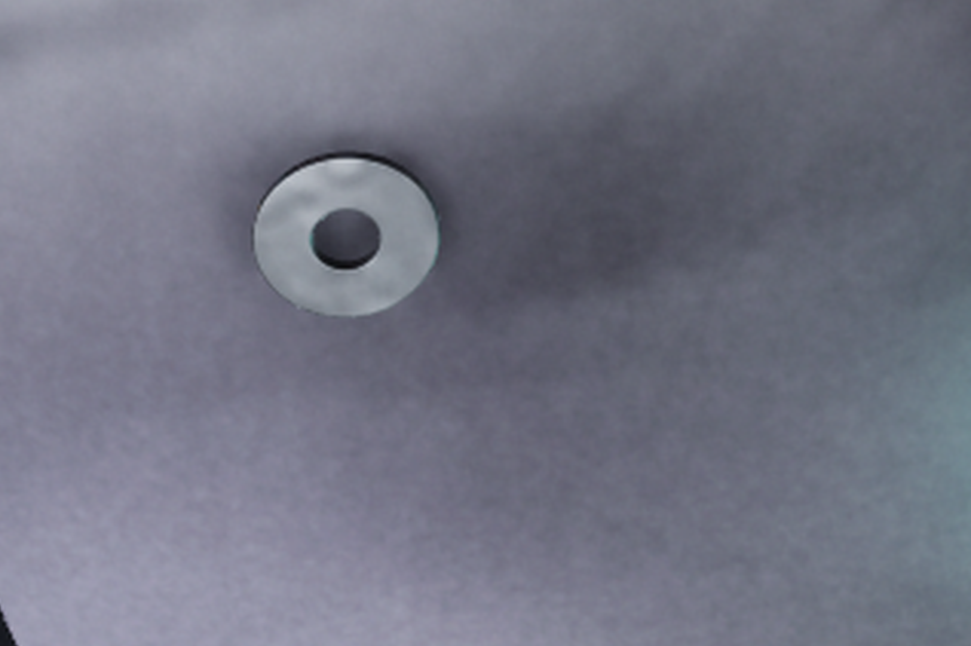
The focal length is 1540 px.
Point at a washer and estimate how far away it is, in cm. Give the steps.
Location: (326, 182)
Edge pixels: (251, 234), (441, 234)
Size in the image = 441 - 251 = 190 px
Real size ≈ 2.0 cm
Distance = focal length · real size / size in the image = 1540 · 2.0 / 190 = 16.2 cm
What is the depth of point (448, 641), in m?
0.191
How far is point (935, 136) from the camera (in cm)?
15.5
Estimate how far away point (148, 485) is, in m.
0.181
